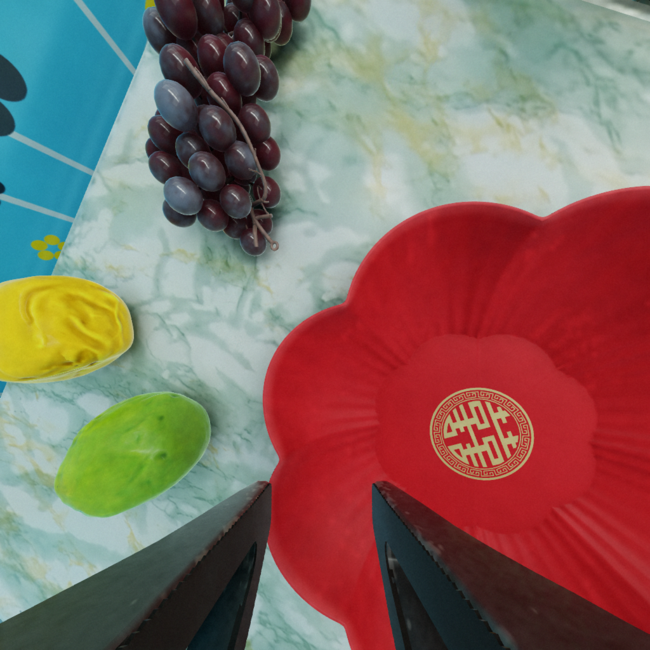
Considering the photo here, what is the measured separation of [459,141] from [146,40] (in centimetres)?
32.2

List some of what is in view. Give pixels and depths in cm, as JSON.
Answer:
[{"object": "yellow fruit", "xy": [53, 321], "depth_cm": 12.7}, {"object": "green fruit", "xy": [126, 437], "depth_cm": 11.5}]

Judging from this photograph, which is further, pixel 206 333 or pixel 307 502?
pixel 206 333

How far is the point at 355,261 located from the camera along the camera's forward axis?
0.149 m

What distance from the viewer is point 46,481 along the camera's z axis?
207 millimetres

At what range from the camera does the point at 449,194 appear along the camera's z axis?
13.7 centimetres

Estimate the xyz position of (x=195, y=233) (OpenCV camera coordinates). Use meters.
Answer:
(-0.106, -0.075, 0.171)

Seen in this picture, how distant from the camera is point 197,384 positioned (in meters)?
0.174

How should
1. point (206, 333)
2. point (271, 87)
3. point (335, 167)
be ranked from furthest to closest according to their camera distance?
point (206, 333) > point (335, 167) > point (271, 87)

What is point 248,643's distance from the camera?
17.2 cm

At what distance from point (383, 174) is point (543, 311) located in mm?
130

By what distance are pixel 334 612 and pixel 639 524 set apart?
0.557ft

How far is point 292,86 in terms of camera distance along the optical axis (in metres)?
0.154

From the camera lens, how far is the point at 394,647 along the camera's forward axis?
0.369 feet

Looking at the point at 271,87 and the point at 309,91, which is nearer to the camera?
the point at 271,87

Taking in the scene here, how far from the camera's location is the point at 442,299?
0.411ft

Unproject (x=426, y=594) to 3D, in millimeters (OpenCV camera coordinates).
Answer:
(15, 39, 30)

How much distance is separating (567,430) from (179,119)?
273 millimetres
